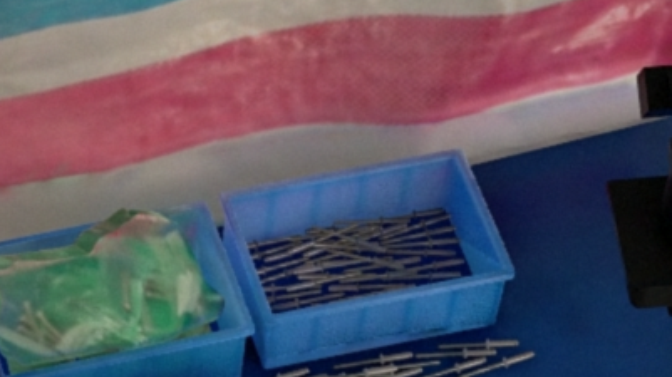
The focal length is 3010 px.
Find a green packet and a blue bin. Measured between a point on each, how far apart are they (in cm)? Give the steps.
Green packet: at (42, 317), depth ≈ 164.4 cm
Blue bin: at (428, 180), depth ≈ 174.5 cm
Gap in the image plane ≈ 23.4 cm
Depth gap = 174.5 - 164.4 = 10.1 cm
Distance = sqrt(gap in the image plane^2 + depth gap^2) = sqrt(23.4^2 + 10.1^2) = 25.5 cm
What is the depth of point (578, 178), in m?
1.793
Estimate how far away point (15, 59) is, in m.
1.663
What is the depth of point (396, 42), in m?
1.743
